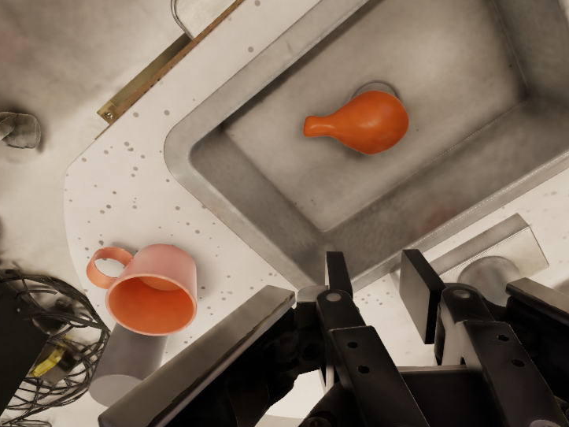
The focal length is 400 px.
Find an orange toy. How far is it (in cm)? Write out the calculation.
Position in the image: (367, 117)
Endpoints: (346, 103), (369, 155)
Size in pixels = √((369 − 346)² + (155 − 103)²) = 57 px
Real size ≈ 4.2 cm
Depth = focal length × real size ÷ size in pixels = 400 × 4.2 ÷ 57 = 29.5 cm
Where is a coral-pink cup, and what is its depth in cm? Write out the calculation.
Position in the image: (163, 295)
Endpoints: (139, 250), (144, 334)
Size in pixels = √((144 − 139)² + (334 − 250)²) = 84 px
Real size ≈ 5.9 cm
Depth = focal length × real size ÷ size in pixels = 400 × 5.9 ÷ 84 = 28.1 cm
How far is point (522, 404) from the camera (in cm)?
7.5
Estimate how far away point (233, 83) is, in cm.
22.7
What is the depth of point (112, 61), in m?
0.721
